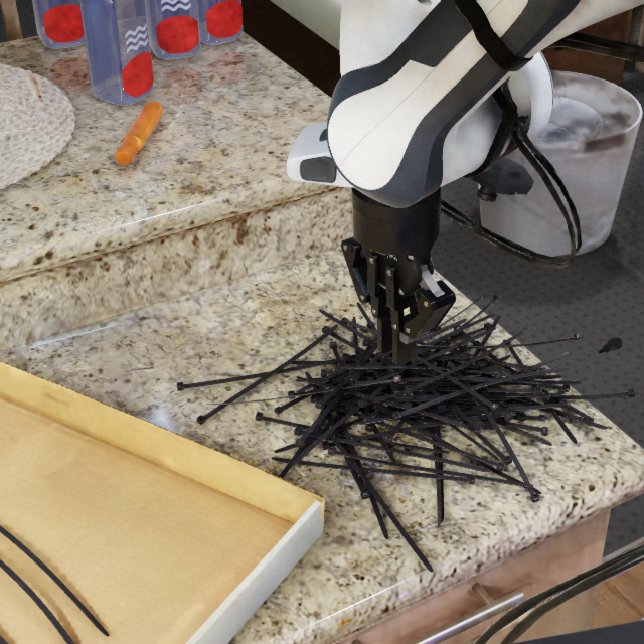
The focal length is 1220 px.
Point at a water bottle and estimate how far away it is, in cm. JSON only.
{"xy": [127, 37], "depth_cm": 138.7}
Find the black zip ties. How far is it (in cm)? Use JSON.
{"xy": [373, 391], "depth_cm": 119.1}
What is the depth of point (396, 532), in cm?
105.4
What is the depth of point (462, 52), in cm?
74.8
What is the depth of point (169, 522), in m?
1.05
